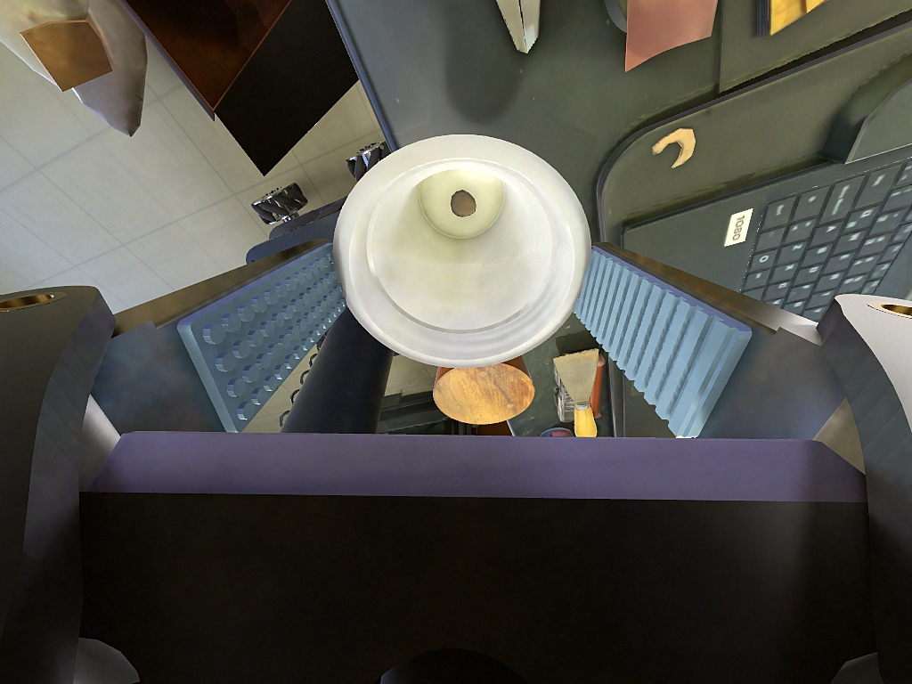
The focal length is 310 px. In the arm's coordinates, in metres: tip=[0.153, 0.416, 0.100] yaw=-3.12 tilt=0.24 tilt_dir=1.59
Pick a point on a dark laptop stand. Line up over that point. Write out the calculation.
Dark laptop stand: at (805, 106)
Going straight down, the gripper lands at: (460, 202)
Gap right in the image ~ 0.217 m
Gap up in the image ~ 0.036 m
Image right, in the arm's axes = (cos(yaw), sin(yaw)) = (cos(-3.12), sin(-3.12)) = (-1.000, -0.022)
Image up, in the arm's axes = (-sin(yaw), cos(yaw)) = (0.022, -1.000)
Move = gap right * image right + gap up * image up = 0.217 * (-1.000, -0.022) + 0.036 * (0.022, -1.000) = (-0.216, -0.041) m
Goal = tip + move = (0.153, 0.416) + (-0.216, -0.041) = (-0.063, 0.375) m
Distance to move = sqrt((-0.216)**2 + (-0.041)**2) = 0.220 m
Lined up already (within 0.02 m)? 0.220 >= 0.02, so no
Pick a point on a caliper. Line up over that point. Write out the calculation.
Caliper: at (511, 23)
Going straight down, the gripper lands at: (460, 202)
Gap right in the image ~ 0.029 m
Gap up in the image ~ 0.071 m
Image right, in the arm's axes = (cos(yaw), sin(yaw)) = (cos(-3.12), sin(-3.12)) = (-1.000, -0.022)
Image up, in the arm's axes = (-sin(yaw), cos(yaw)) = (0.022, -1.000)
Move = gap right * image right + gap up * image up = 0.029 * (-1.000, -0.022) + 0.071 * (0.022, -1.000) = (-0.027, -0.072) m
Goal = tip + move = (0.153, 0.416) + (-0.027, -0.072) = (0.126, 0.344) m
Distance to move = sqrt((-0.027)**2 + (-0.072)**2) = 0.077 m
Lined up already (within 0.02 m)? 0.077 >= 0.02, so no
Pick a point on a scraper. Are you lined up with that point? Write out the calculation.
Scraper: at (568, 366)
Going straight down, the gripper lands at: (460, 202)
Gap right in the image ~ 0.125 m
Gap up in the image ~ -0.197 m
Image right, in the arm's axes = (cos(yaw), sin(yaw)) = (cos(-3.12), sin(-3.12)) = (-1.000, -0.022)
Image up, in the arm's axes = (-sin(yaw), cos(yaw)) = (0.022, -1.000)
Move = gap right * image right + gap up * image up = 0.125 * (-1.000, -0.022) + (-0.197) * (0.022, -1.000) = (-0.129, 0.194) m
Goal = tip + move = (0.153, 0.416) + (-0.129, 0.194) = (0.024, 0.610) m
Distance to move = sqrt((-0.129)**2 + 0.194**2) = 0.233 m
Lined up (within 0.02 m)? 0.233 >= 0.02, so no
